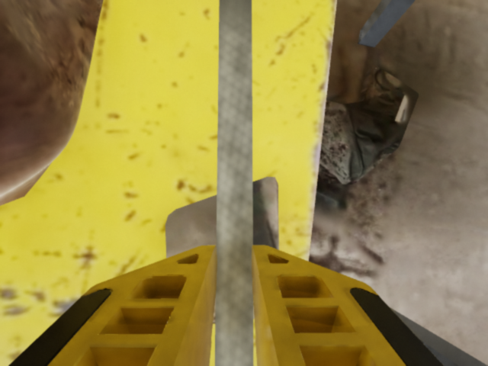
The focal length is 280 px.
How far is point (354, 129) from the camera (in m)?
0.671
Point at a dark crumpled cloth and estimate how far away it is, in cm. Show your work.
Position in the image: (361, 126)
Edges: (339, 183), (383, 70)
Apparent span = sqrt((383 - 339)^2 + (183 - 70)^2) = 121 px
Physical span ≈ 30.5 cm
Distance from the camera = focal length * physical span / apparent span = 280 * 30.5 / 121 = 70.6 cm
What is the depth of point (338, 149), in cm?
67.1
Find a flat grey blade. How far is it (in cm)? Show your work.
Position in the image: (236, 113)
Edges: (217, 183), (252, 183)
Apparent span = 252 - 217 = 35 px
Physical span ≈ 1.2 cm
Distance from the camera = focal length * physical span / apparent span = 280 * 1.2 / 35 = 9.6 cm
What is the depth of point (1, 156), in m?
0.106
